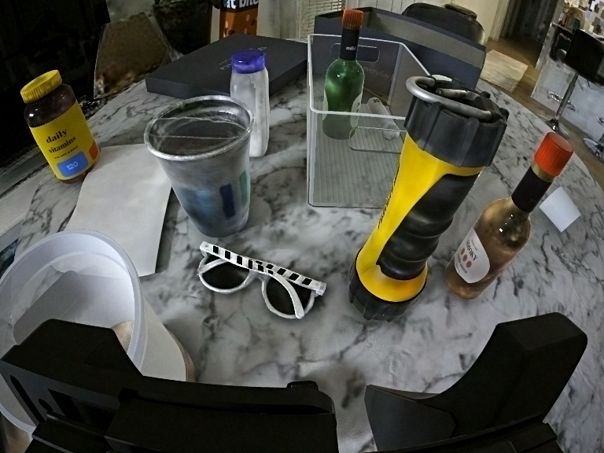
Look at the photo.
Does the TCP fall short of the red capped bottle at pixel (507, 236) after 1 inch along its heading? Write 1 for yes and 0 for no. 1
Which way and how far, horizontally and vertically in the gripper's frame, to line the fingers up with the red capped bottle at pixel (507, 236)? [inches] right by 6.3, then up by 2.1
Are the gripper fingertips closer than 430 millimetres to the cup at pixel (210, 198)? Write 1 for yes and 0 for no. 1
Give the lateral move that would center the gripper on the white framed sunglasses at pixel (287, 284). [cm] left by 1.2
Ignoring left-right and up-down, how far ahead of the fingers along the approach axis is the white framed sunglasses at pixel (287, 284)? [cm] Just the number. 12.7
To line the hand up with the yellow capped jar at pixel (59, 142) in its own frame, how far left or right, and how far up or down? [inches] left by 12.7, then up by 5.2
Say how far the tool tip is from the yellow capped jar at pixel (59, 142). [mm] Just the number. 416
